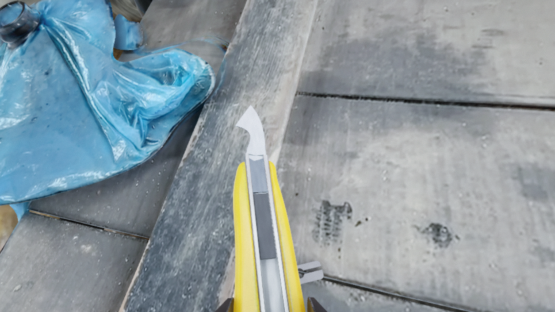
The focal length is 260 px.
What distance is the small grey metal plate located at (x=319, y=276) from the camera at? (in inches)
Answer: 6.4 inches
Please estimate how far the dark ring lies ahead of the gripper tips along its pointing axis. (in inches)
Answer: 7.4 inches
If the end effector should aim straight at the dark ring, what in-plane move is needed? (in inches)
Answer: 9.8 inches to the left, 6.9 inches up
Does the end effector need a leftward or rightward shift to align with the small grey metal plate located at (x=319, y=276)?
Answer: right
